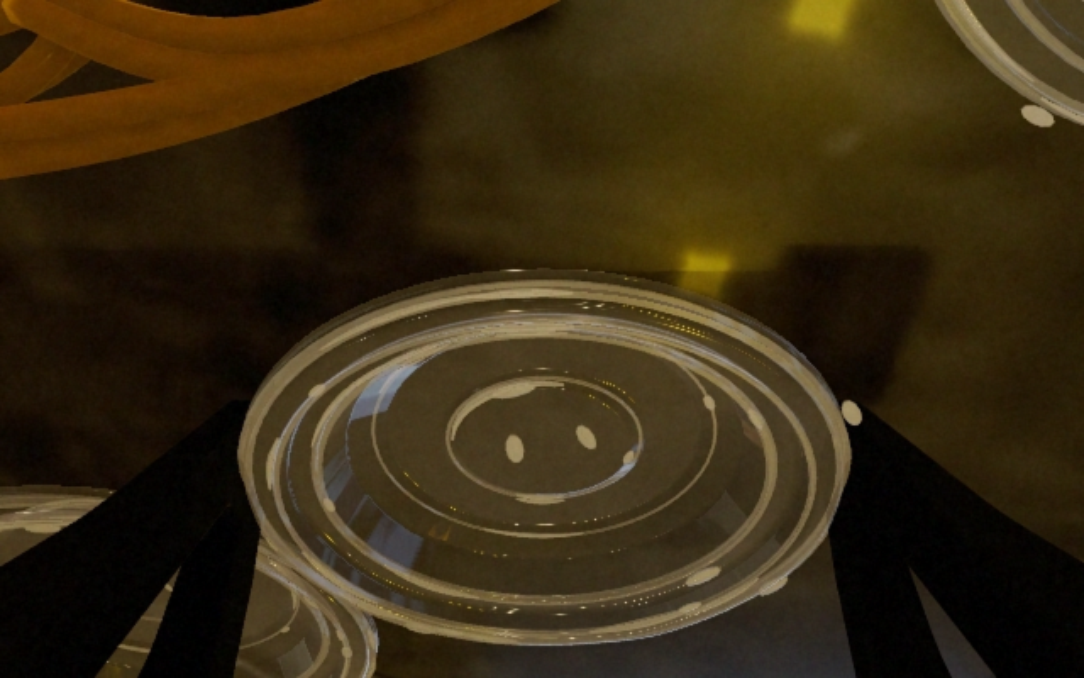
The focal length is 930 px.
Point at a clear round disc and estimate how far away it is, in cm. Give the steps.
Position in the image: (429, 395)
Edge pixels: (237, 456), (851, 456)
Size in the image = 851 - 237 = 614 px
Real size ≈ 8.0 cm
Depth = focal length × real size / size in the image = 930 × 8.0 / 614 = 12.1 cm
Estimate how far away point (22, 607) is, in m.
0.083
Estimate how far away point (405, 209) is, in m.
0.119
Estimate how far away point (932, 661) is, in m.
0.116
